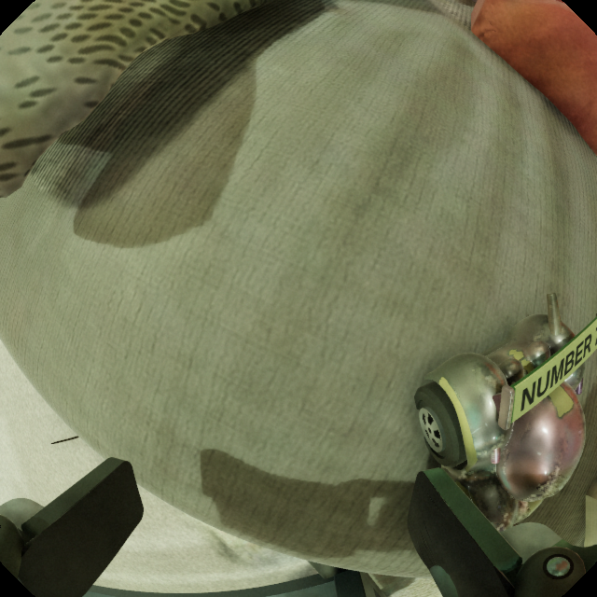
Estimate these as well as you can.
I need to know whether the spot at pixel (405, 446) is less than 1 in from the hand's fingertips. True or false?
False
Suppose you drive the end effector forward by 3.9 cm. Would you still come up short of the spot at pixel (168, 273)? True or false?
False
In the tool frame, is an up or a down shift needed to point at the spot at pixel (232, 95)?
Up
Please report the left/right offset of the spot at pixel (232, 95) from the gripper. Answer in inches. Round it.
Left: 1 in
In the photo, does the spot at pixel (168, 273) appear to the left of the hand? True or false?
True
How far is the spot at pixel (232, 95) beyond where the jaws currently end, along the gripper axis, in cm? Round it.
Approx. 4 cm
